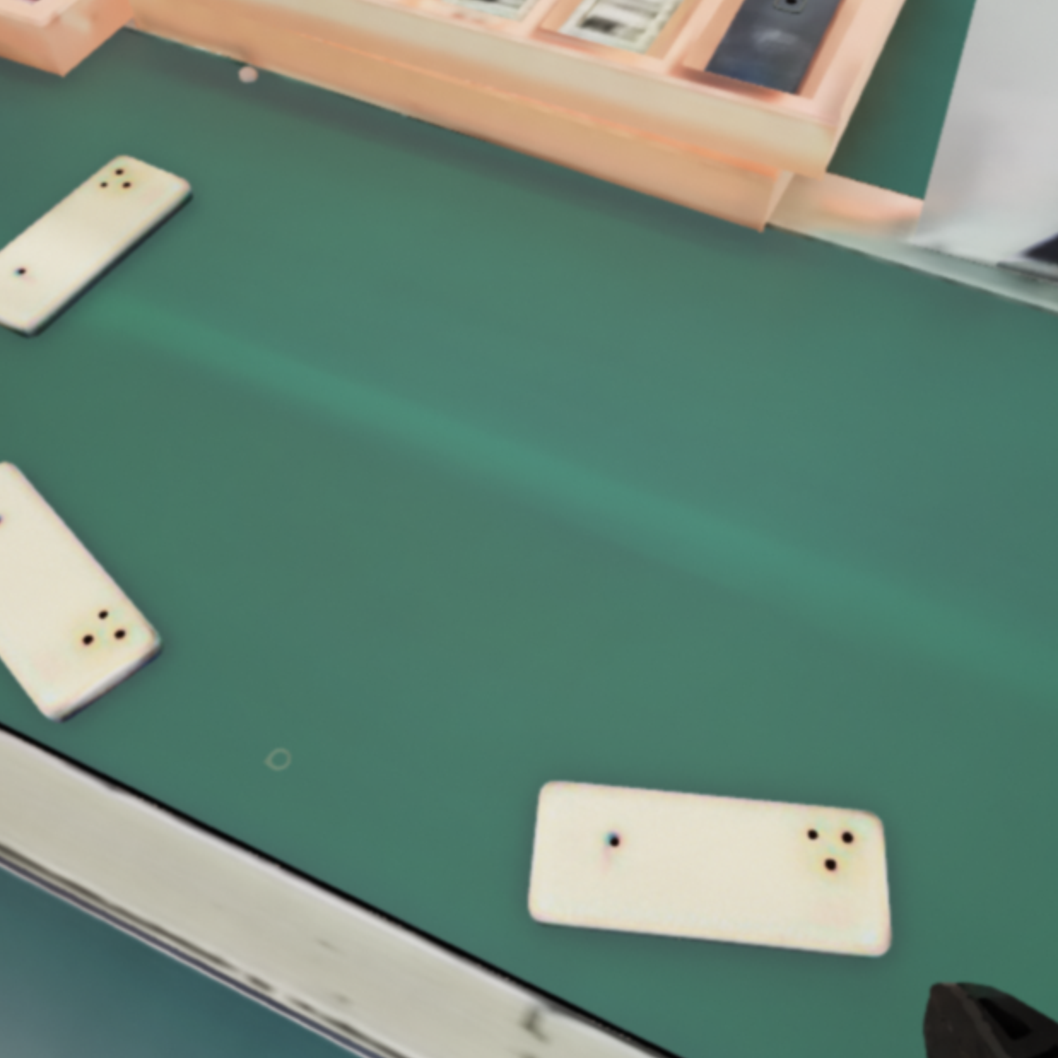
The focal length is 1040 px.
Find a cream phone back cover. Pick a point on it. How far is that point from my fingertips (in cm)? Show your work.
Where the fingertips would meet: pixel (464, 868), depth ≈ 11.9 cm
Cream phone back cover: pixel (766, 857), depth ≈ 36.0 cm
Ahead = object depth - fingertip depth = 36.0 - 11.9 = 24.1 cm
Right of the fingertips ≈ 8.5 cm
Down from the fingertips ≈ 6.4 cm
Straight-line distance = sqrt(ahead^2 + right^2 + down^2) = sqrt(24.1^2 + 8.5^2 + 6.4^2) = 26.3 cm
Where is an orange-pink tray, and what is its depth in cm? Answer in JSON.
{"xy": [535, 120], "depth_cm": 54.7}
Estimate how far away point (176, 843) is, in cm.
36.7
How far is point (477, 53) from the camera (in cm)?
53.4
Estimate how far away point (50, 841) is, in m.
0.366
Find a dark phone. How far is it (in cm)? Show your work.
Pixel: (780, 12)
Edge pixels: (740, 5), (823, 47)
Size in pixels = sqrt((823 - 740)^2 + (47 - 5)^2) = 93 px
True size ≈ 5.0 cm
Depth = focal length * true size / size in pixels = 1040 * 5.0 / 93 = 55.9 cm
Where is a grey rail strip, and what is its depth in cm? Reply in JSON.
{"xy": [99, 834], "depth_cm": 36.8}
